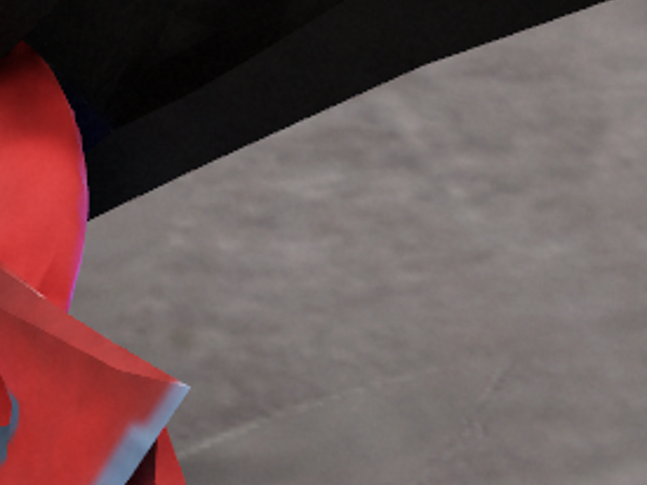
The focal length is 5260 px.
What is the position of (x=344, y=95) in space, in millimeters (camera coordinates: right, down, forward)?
(2, -12, 427)

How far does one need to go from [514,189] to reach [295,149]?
0.025 metres

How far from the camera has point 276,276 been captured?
0.566 metres

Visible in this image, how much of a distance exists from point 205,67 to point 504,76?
7.14 inches

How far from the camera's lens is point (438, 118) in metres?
0.595

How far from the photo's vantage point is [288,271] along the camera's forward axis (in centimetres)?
56.7

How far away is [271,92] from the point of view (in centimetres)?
42.6

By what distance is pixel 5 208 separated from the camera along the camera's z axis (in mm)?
411

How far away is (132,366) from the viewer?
384 mm

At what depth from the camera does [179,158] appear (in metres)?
0.429

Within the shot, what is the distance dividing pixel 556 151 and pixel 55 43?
0.537 feet

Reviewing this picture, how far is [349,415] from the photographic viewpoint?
1.793ft

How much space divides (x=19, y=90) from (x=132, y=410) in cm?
4.5

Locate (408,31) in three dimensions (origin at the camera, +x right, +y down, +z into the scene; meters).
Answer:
(0.007, -0.017, 0.424)

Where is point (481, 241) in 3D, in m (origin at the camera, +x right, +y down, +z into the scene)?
(0.017, 0.000, 0.575)

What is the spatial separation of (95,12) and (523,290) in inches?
5.57

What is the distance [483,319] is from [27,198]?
15.7 cm

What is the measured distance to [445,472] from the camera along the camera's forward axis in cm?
54.0
